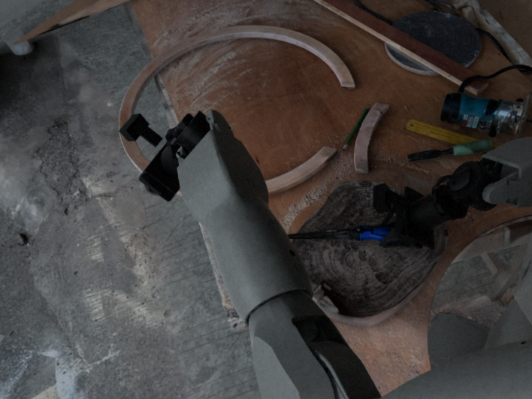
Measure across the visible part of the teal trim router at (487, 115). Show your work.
Physical size ≈ 18.5 cm
Edges: (440, 115), (526, 115)
Apparent size = 526 - 440 = 86 px
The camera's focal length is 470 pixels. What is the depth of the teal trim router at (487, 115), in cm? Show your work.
Depth = focal length * physical size / apparent size = 470 * 18.5 / 86 = 101.1 cm
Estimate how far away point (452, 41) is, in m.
1.275
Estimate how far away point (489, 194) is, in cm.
69.6
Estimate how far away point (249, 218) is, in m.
0.607
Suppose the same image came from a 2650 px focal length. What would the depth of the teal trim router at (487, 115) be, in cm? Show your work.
Depth = focal length * physical size / apparent size = 2650 * 18.5 / 86 = 570.1 cm
